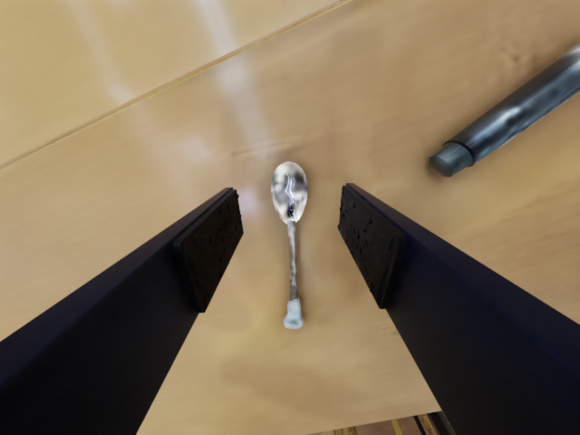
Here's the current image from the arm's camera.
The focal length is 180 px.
My camera shows the black marker pen located at (476, 133); should I move up or down in this frame to point straight at it?
up
My camera shows point (558, 71); should I move up or down in this frame to point straight at it?
up
My camera shows point (483, 128); should I move up or down in this frame to point straight at it?
up
